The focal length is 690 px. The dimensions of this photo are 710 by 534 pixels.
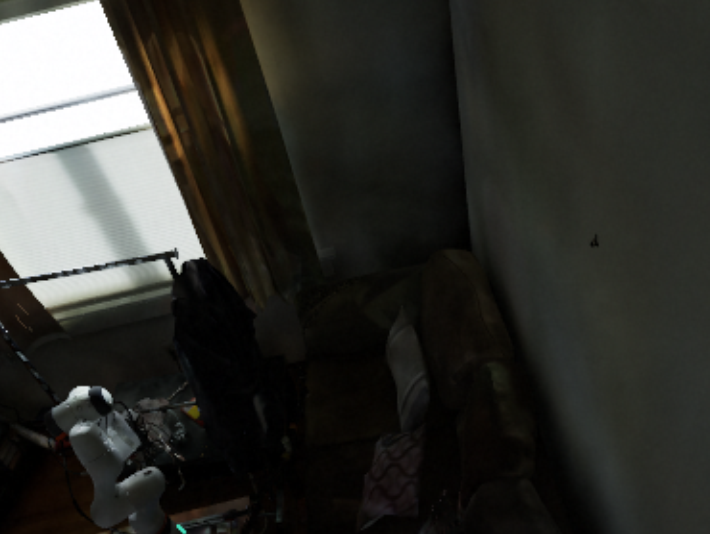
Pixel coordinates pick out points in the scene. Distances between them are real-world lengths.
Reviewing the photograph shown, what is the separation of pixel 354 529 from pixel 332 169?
5.316 ft

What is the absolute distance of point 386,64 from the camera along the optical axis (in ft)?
10.00

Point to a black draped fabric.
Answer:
(210,312)

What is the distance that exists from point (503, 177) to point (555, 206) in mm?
633

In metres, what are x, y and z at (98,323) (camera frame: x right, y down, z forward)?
(-1.352, 0.306, 3.666)

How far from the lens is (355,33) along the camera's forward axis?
293.1 centimetres

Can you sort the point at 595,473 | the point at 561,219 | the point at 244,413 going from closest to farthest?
the point at 561,219
the point at 595,473
the point at 244,413

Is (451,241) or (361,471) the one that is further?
(451,241)

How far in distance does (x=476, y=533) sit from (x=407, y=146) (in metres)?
1.80

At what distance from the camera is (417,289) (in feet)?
10.99

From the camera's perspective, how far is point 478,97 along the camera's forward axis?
2768mm

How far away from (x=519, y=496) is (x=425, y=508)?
0.59 metres

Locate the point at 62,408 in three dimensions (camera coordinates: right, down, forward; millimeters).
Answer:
(-942, 458, 2216)

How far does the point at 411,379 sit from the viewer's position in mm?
2967

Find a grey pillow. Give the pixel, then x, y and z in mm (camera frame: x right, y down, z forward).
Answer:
(398, 344), at (205, 367, 3200)

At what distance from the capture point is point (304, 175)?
327.7 centimetres

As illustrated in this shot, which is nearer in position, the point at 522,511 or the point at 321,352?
the point at 522,511

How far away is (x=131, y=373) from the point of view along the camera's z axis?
3.99 meters

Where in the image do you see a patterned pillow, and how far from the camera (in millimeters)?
(394, 479), 2621 millimeters

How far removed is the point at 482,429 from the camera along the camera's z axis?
100.59 inches
